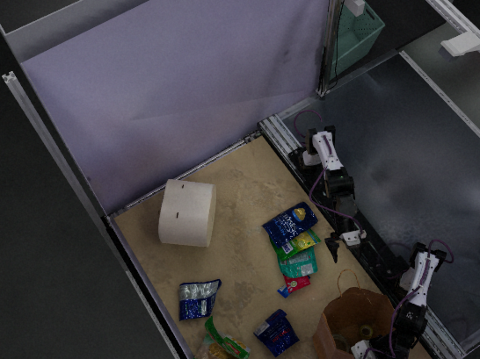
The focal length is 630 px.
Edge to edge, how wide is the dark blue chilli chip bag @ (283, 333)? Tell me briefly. 0.4 feet or so.
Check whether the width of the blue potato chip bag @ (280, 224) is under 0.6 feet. Yes
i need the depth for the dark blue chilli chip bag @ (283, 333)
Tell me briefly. Approximately 7.3 feet.
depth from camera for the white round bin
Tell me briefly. Maybe 7.3 feet.
